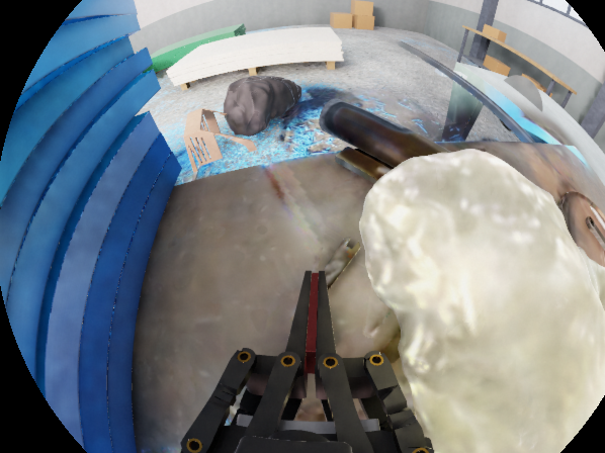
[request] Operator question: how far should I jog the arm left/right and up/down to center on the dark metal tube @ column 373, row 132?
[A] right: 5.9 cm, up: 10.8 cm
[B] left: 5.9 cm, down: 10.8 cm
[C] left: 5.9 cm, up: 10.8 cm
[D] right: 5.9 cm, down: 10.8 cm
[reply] [A]
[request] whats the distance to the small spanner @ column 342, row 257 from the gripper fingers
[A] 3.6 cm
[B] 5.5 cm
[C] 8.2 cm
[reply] [A]
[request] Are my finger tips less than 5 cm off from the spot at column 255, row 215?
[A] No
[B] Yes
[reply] [A]
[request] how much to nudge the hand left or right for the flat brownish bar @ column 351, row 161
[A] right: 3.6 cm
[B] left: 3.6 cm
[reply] [A]
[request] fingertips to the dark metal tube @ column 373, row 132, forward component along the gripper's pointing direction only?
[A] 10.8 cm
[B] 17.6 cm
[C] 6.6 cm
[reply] [A]
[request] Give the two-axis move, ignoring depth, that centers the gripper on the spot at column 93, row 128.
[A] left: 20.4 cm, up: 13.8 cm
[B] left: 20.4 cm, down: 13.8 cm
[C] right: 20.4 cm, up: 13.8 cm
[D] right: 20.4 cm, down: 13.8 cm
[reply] [A]
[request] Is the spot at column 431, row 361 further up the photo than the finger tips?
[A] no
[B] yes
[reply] [A]
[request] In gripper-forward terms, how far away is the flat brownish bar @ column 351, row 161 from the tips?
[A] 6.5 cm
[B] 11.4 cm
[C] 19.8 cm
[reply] [B]
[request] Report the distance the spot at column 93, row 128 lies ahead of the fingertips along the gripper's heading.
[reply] 0.7 cm
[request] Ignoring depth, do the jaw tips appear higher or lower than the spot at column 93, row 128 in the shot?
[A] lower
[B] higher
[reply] [A]
